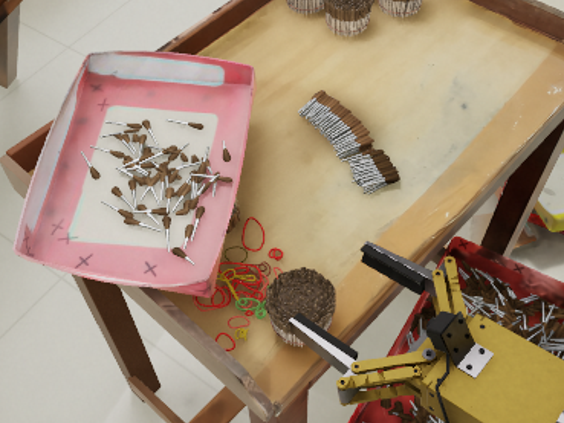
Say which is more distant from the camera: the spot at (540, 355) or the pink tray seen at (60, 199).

pink tray seen at (60, 199)

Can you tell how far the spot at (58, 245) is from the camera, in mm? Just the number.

735

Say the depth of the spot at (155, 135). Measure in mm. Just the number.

831

